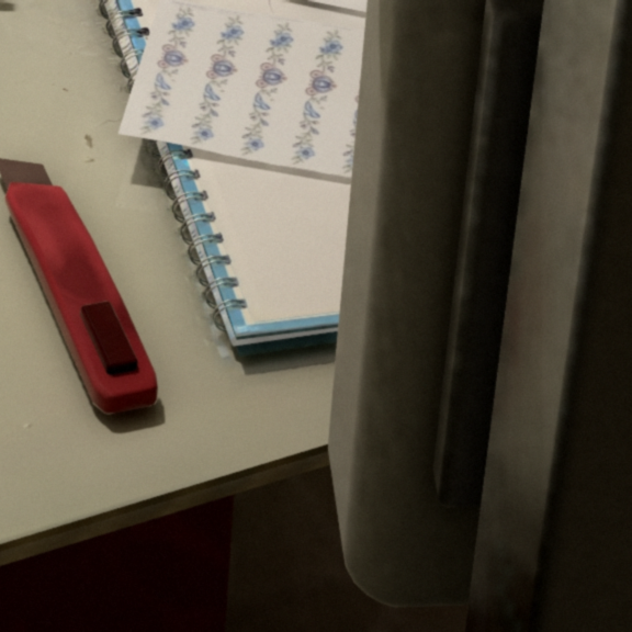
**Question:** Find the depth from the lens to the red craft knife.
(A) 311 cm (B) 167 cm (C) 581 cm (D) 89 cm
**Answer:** (B)

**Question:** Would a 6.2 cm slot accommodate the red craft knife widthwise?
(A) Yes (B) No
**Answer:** (A)

